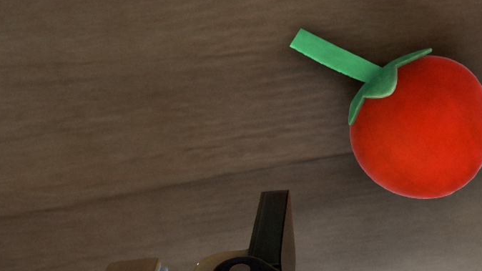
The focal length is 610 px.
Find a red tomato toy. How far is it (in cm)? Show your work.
Pixel: (420, 121)
Edge pixels: (349, 126), (458, 62)
Apparent size = sqrt((458 - 349)^2 + (126 - 62)^2) = 126 px
Actual size ≈ 4.5 cm
Distance = focal length * actual size / apparent size = 610 * 4.5 / 126 = 21.8 cm
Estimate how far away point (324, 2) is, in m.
0.23
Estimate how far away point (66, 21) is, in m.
0.23
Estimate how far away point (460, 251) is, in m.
0.29
